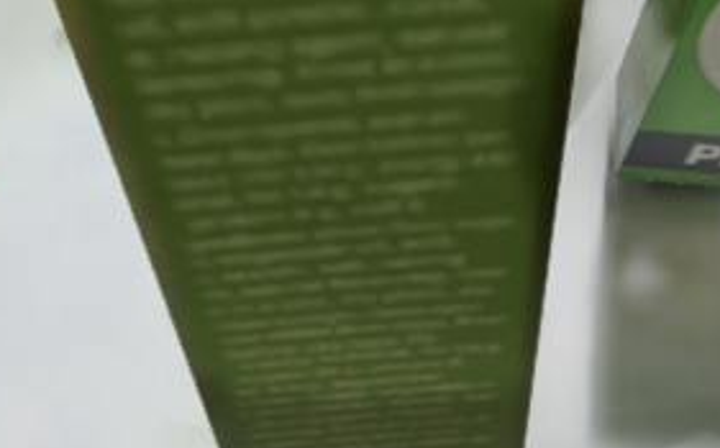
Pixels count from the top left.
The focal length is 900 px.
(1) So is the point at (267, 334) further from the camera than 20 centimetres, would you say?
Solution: no
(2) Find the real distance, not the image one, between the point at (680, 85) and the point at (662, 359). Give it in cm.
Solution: Estimated: 8.6 centimetres.
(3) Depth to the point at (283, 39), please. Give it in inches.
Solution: Roughly 2.6 inches from the viewpoint.
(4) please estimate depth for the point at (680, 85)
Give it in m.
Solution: I'd say 0.243 metres.
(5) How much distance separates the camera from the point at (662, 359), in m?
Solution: About 0.275 metres from the camera.
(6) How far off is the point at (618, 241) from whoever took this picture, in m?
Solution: Looks like 0.291 metres.
